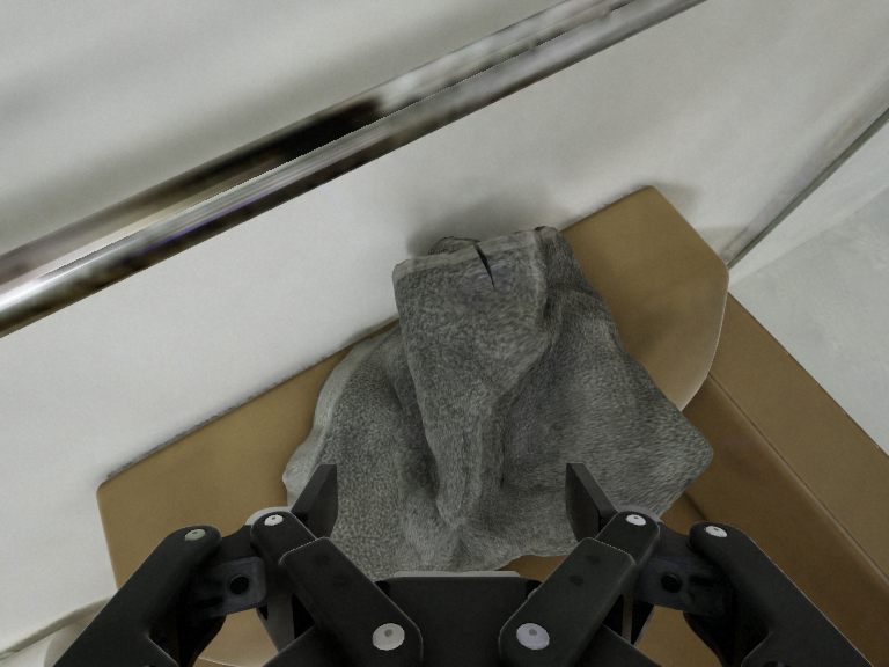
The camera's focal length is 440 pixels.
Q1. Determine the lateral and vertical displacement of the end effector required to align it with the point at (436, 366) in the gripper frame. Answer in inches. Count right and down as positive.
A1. (-0.3, -1.0)

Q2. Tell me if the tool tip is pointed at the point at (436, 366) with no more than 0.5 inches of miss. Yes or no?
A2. No

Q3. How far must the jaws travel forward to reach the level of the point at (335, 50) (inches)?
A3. 0.7

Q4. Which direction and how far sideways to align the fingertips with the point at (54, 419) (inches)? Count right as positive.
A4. -9.5

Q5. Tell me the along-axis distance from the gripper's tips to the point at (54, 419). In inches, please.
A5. 3.5

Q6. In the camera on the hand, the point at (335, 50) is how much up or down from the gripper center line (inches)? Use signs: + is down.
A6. -6.6

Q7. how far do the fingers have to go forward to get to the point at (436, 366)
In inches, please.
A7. 3.3

